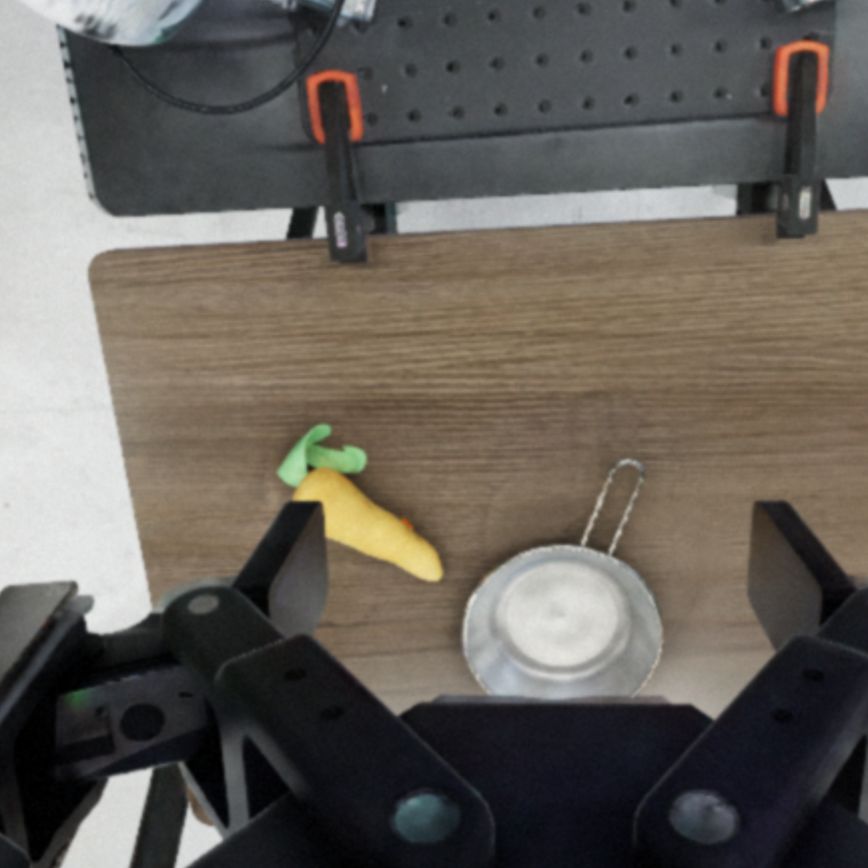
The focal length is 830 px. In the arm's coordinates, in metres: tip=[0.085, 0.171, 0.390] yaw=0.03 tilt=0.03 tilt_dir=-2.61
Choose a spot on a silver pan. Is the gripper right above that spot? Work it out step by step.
Silver pan: pixel (574, 606)
Spot straight below the gripper: (538, 265)
Gap right in the image ~ 0.027 m
Gap up in the image ~ -0.241 m
Image right, in the arm's axes = (cos(yaw), sin(yaw)) = (cos(0.03), sin(0.03)) = (1.000, 0.030)
Image up, in the arm's axes = (-sin(yaw), cos(yaw)) = (-0.030, 1.000)
Move = gap right * image right + gap up * image up = 0.027 * (1.000, 0.030) + (-0.241) * (-0.030, 1.000) = (0.034, -0.240) m
Target = tip + move = (0.085, 0.171) + (0.034, -0.240) = (0.119, -0.069) m
Distance to move = sqrt(0.034**2 + (-0.240)**2) = 0.242 m
Lined up (within 0.02 m)? 0.242 >= 0.02, so no
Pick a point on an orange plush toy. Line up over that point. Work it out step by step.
Orange plush toy: pixel (383, 540)
Spot straight below the gripper: (538, 265)
Gap right in the image ~ -0.100 m
Gap up in the image ~ -0.176 m
Image right, in the arm's axes = (cos(yaw), sin(yaw)) = (cos(0.03), sin(0.03)) = (1.000, 0.030)
Image up, in the arm's axes = (-sin(yaw), cos(yaw)) = (-0.030, 1.000)
Move = gap right * image right + gap up * image up = -0.100 * (1.000, 0.030) + (-0.176) * (-0.030, 1.000) = (-0.095, -0.179) m
Target = tip + move = (0.085, 0.171) + (-0.095, -0.179) = (-0.010, -0.008) m
Distance to move = sqrt((-0.095)**2 + (-0.179)**2) = 0.203 m
Lined up already (within 0.02 m)? 0.203 >= 0.02, so no
